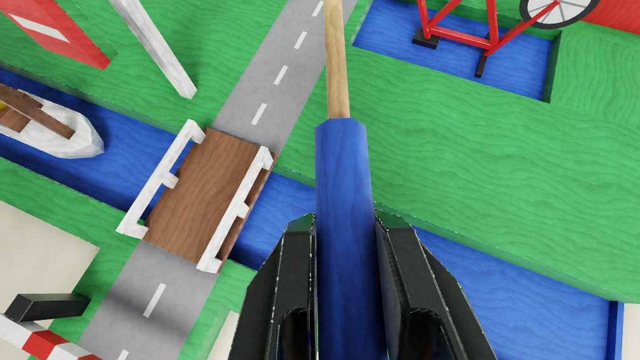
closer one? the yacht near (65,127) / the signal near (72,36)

signal

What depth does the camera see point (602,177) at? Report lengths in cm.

20.2

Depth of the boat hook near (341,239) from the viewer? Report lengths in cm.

8.3

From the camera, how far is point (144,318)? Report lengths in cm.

17.8

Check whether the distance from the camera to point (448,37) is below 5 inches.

no

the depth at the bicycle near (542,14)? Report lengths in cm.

20.6

